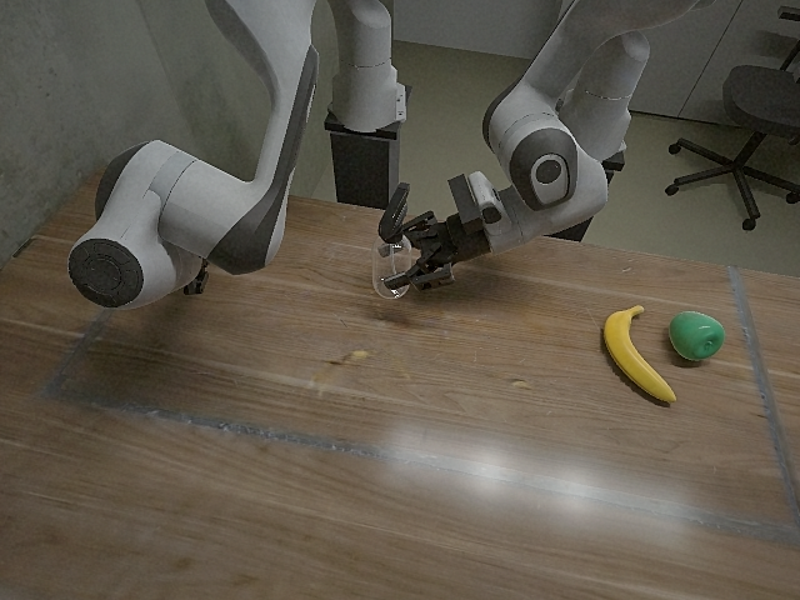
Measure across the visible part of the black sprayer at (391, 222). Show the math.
Real span ≈ 8.2 cm
Opposite edges: (388, 243), (397, 186)
Apparent span = √((397 - 388)² + (243 - 186)²) = 58 px
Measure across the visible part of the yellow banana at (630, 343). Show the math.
Real span ≈ 13.8 cm
Opposite edges: (619, 311), (649, 393)
Apparent span = √((649 - 619)² + (393 - 311)²) = 87 px
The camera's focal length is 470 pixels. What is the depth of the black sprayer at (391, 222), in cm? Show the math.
Depth = focal length × real span / apparent span = 470 × 8.2 / 58 = 66.4 cm
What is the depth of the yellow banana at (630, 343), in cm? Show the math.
Depth = focal length × real span / apparent span = 470 × 13.8 / 87 = 74.6 cm
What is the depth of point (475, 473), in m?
0.623
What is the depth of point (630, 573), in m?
0.558
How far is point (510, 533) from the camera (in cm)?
58.0
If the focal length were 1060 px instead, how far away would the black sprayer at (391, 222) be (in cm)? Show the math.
Depth = focal length × real span / apparent span = 1060 × 8.2 / 58 = 149.9 cm
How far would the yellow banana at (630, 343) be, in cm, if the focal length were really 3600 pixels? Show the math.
Depth = focal length × real span / apparent span = 3600 × 13.8 / 87 = 571.0 cm
